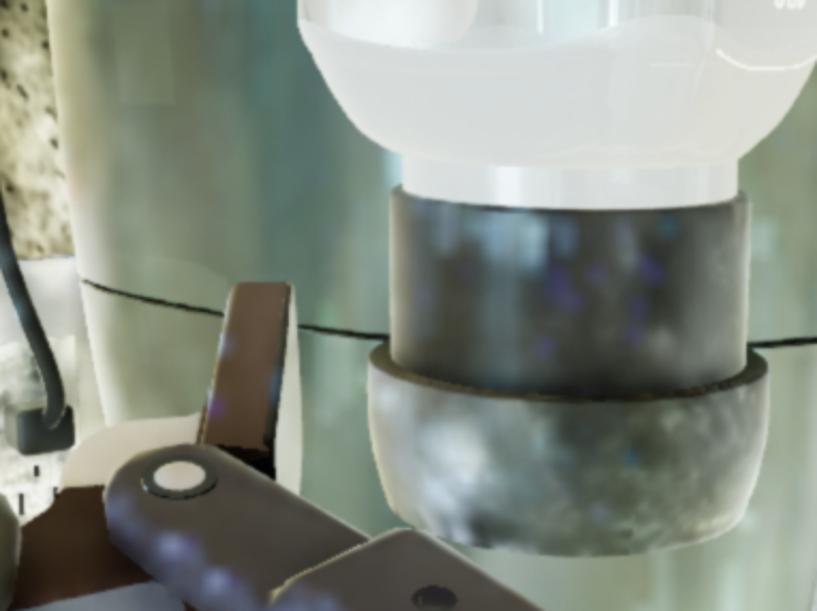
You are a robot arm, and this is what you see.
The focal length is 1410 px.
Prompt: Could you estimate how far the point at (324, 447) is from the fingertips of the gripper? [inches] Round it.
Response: 6 inches

